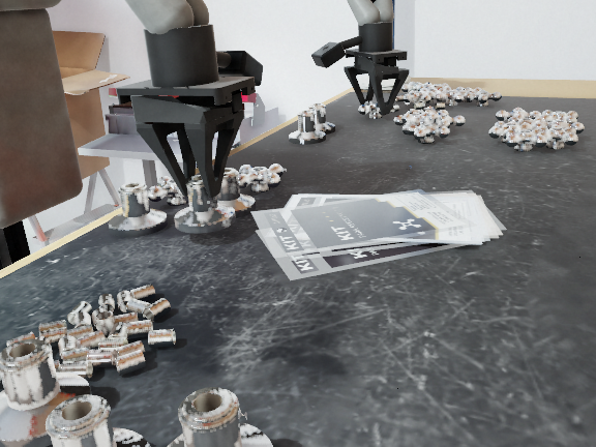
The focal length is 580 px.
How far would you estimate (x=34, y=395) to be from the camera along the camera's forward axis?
30.5 cm

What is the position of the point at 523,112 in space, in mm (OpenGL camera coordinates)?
(348, 172, -879)

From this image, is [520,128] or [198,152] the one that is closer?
[198,152]

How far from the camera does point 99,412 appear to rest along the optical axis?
0.26 meters

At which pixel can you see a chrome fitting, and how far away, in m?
(185, 220), 0.521 m

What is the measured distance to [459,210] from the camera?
1.807 ft

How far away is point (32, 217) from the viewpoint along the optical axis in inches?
72.73

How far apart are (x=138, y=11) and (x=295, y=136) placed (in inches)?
16.90

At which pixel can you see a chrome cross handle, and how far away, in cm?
[246, 177], 64.3 cm

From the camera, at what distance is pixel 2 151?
77.5 centimetres

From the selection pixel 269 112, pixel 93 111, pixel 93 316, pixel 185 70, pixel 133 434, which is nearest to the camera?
pixel 133 434

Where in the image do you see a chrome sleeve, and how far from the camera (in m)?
(66, 366), 0.348 m

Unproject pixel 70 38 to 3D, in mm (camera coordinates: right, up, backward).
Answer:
(-768, 626, -1973)

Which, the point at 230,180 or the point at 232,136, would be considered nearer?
the point at 232,136

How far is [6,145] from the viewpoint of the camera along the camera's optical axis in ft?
2.56

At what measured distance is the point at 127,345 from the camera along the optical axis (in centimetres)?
36.5

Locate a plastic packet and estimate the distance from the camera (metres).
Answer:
(365, 224), 0.523 metres

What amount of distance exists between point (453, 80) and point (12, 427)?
4.164ft

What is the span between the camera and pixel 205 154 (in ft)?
1.59

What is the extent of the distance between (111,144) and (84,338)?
4.498ft

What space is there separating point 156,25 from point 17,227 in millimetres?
625
